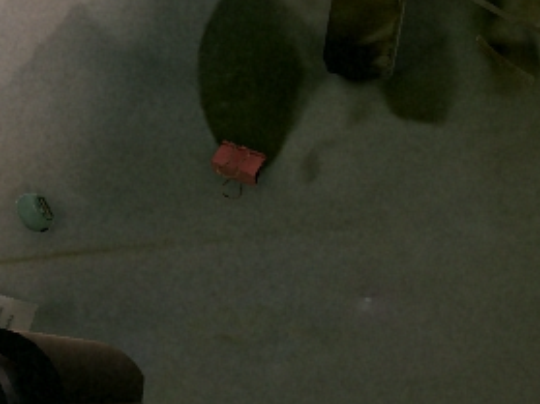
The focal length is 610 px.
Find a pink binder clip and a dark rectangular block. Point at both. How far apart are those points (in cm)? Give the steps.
Pink binder clip: at (231, 161), depth ≈ 54.5 cm
Dark rectangular block: at (364, 8), depth ≈ 51.7 cm
Offset in the image plane ≈ 17.2 cm
Depth offset = 54.5 - 51.7 = 2.8 cm
Total distance = √(offset in the image plane² + depth offset²) = √(17.2² + 2.8²) = 17.4 cm
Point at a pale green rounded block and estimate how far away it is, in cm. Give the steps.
Location: (33, 203)
Edge pixels: (24, 195), (45, 231)
Size in pixels = √((45 - 24)² + (231 - 195)²) = 42 px
True size ≈ 3.6 cm
Depth = focal length × true size / size in pixels = 610 × 3.6 / 42 = 52.3 cm
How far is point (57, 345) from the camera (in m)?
0.32
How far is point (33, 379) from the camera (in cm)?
30.2
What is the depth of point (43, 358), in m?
0.30
